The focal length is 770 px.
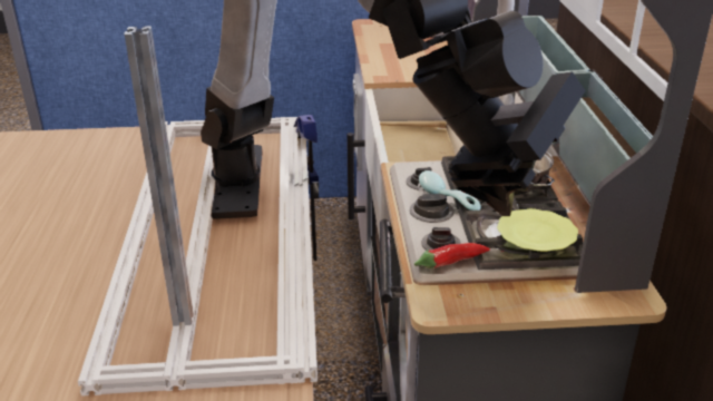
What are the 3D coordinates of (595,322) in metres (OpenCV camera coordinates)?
(0.266, 0.136, 0.855)

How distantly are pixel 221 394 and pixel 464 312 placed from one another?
283mm

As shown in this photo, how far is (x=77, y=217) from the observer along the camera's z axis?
1.043 metres

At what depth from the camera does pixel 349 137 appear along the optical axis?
155.1 centimetres

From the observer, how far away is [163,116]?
0.707 metres

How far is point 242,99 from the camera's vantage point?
0.990 m

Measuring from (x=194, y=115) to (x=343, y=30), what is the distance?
42.9cm

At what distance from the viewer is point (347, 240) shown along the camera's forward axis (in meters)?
1.945

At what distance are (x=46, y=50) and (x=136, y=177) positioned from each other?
84.3 cm

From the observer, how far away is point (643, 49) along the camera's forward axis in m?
1.170

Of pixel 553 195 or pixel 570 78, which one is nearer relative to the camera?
pixel 570 78

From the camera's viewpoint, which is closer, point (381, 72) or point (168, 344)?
point (168, 344)

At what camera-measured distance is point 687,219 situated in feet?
3.532

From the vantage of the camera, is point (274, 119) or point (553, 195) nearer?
point (553, 195)

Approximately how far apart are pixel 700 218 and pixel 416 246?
1.327ft

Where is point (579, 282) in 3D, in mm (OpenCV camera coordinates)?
(257, 94, 882)

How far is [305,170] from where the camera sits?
1.111 metres

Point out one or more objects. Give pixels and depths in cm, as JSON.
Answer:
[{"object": "stove knob", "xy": [439, 208], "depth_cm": 100.8}, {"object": "teal brush", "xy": [427, 181], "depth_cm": 103.5}, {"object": "yellow green plate", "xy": [557, 228], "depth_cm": 94.0}, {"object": "red pepper", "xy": [449, 255], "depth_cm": 90.7}, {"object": "oven door", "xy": [387, 374], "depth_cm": 127.4}]
